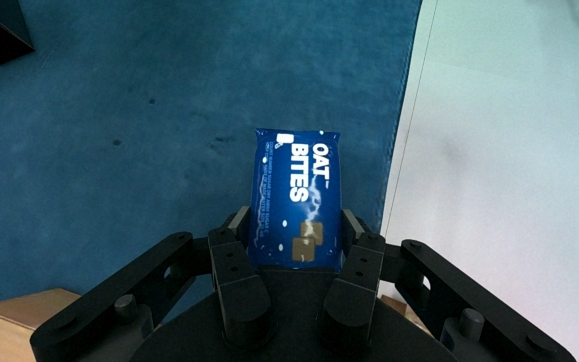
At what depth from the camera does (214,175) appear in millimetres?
227

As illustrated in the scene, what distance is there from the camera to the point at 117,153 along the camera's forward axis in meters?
0.234

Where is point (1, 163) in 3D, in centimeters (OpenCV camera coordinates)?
(-31.8, -1.9, 23.2)

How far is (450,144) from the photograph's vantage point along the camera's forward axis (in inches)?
39.62

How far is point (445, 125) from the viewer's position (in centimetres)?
103.1

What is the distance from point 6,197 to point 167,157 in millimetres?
171

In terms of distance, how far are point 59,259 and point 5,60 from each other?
0.265 metres

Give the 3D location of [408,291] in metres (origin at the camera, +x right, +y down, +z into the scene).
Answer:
(0.055, 0.051, 0.097)

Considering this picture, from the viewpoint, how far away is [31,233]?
0.213 m

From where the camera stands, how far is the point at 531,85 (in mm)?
1084

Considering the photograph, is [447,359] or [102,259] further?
[102,259]

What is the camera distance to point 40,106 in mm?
249

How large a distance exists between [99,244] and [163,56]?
230 mm

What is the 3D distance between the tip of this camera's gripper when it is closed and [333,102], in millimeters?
162

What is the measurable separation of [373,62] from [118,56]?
32.1 centimetres

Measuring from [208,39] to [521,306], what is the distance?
1.351m

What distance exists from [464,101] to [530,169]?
42.6cm

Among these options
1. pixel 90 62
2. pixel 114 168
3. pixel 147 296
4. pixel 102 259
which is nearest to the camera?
pixel 147 296

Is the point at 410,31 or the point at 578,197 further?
the point at 578,197

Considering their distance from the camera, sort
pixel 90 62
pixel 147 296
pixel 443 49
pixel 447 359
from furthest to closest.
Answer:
1. pixel 443 49
2. pixel 90 62
3. pixel 147 296
4. pixel 447 359

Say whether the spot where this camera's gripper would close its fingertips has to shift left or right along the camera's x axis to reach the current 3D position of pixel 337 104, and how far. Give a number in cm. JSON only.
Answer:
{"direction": "right", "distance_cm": 5.2}

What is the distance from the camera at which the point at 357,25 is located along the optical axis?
0.905 ft

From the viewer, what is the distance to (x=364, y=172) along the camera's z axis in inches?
8.90

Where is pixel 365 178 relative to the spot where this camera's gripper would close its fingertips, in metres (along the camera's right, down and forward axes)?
(0.077, -0.032, 0.073)

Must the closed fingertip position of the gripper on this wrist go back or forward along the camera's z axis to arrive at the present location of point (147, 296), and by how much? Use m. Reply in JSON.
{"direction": "back", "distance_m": 0.075}

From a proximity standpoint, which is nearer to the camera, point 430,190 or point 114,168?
point 114,168

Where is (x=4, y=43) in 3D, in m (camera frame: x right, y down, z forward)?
(-0.335, -0.161, 0.247)
